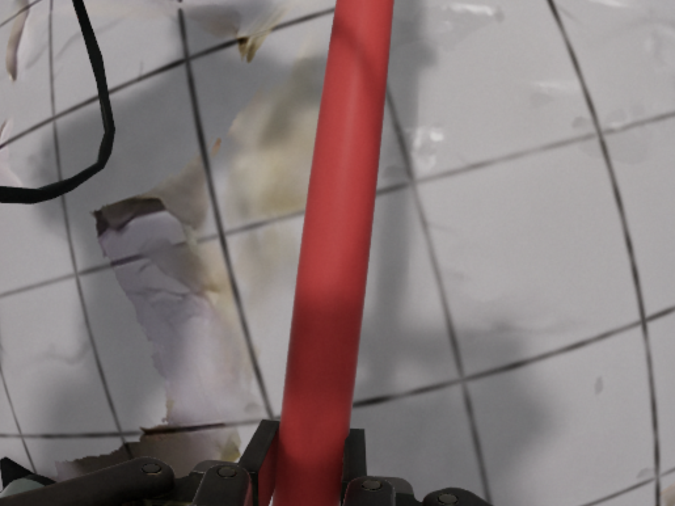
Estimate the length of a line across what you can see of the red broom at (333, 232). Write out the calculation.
Real size ~ 2.2 cm
Opposite edges: (303, 229), (370, 237)
Size in the image = sqrt((370 - 303)**2 + (237 - 229)**2) = 67 px
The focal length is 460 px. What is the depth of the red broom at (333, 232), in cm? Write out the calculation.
Depth = focal length * real size / size in the image = 460 * 2.2 / 67 = 15.1 cm
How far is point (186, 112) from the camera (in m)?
0.357
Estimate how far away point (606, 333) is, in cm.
30.6
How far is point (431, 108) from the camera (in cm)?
33.2
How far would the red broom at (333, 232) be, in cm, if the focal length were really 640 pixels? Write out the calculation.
Depth = focal length * real size / size in the image = 640 * 2.2 / 67 = 21.0 cm
